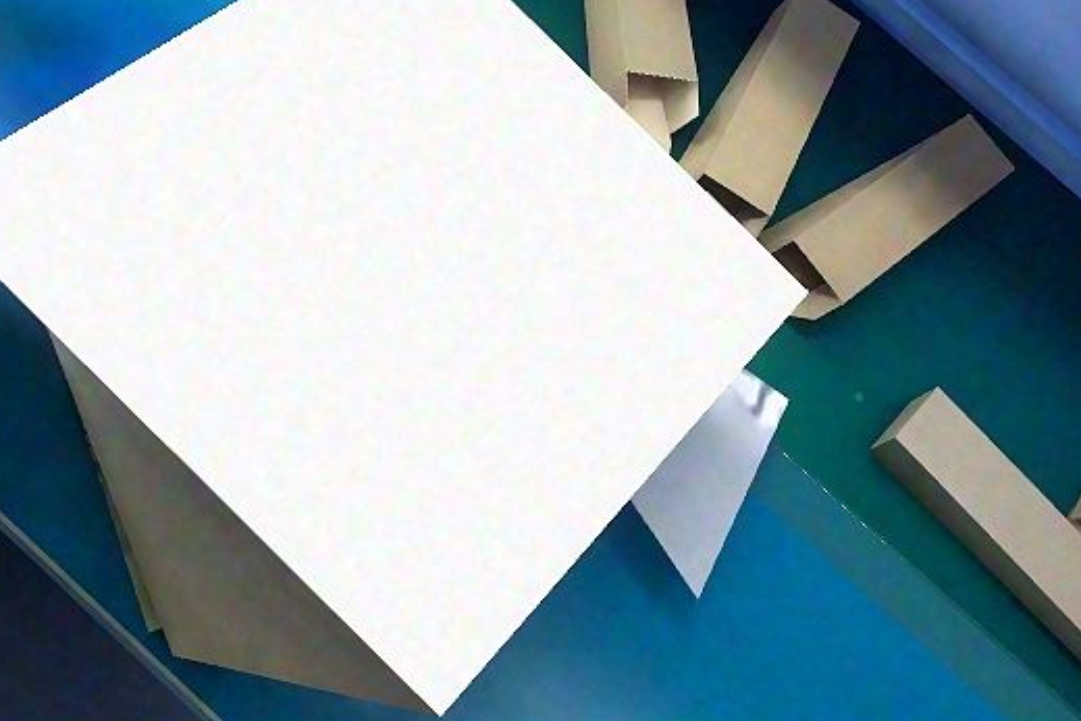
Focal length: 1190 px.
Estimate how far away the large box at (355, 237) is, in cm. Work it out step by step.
Actual span ~ 35.3 cm
Endpoints: (162, 45), (624, 504)
Span in the image = sqrt((624 - 162)**2 + (504 - 45)**2) = 651 px
Distance = focal length * actual span / span in the image = 1190 * 35.3 / 651 = 64.5 cm
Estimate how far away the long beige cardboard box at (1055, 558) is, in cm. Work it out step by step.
Actual span ~ 7.2 cm
Endpoints: (1016, 598), (1080, 534)
Span in the image = sqrt((1080 - 1016)**2 + (598 - 534)**2) = 91 px
Distance = focal length * actual span / span in the image = 1190 * 7.2 / 91 = 94.2 cm
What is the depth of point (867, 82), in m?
1.15
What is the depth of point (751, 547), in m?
0.89
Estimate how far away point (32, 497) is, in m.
0.74
